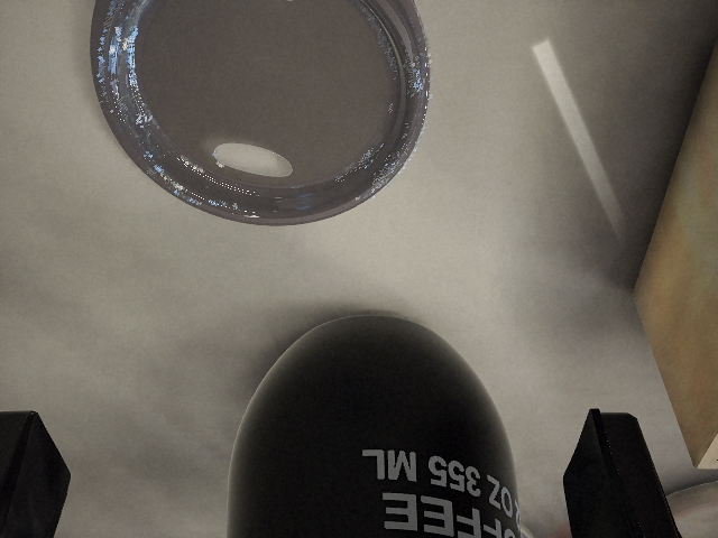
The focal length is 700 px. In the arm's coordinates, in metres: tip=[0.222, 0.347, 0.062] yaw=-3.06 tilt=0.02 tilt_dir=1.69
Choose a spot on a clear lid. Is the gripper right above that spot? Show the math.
Clear lid: pixel (298, 76)
Going straight down, the gripper lands at: (331, 141)
Gap right in the image ≈ -0.008 m
Gap up in the image ≈ 0.018 m
Image right, in the arm's axes = (cos(yaw), sin(yaw)) = (cos(-3.06), sin(-3.06)) = (-0.997, -0.082)
Image up, in the arm's axes = (-sin(yaw), cos(yaw)) = (0.082, -0.997)
Move = gap right × image right + gap up × image up = -0.008 × (-0.997, -0.082) + 0.018 × (0.082, -0.997) = (0.009, -0.017) m
New position = tip + move = (0.222, 0.347) + (0.009, -0.017) = (0.231, 0.330) m
Length of the move = √(0.009² + (-0.017)²) = 0.019 m
Lined up (within 0.02 m)? 0.019 < 0.02, so yes
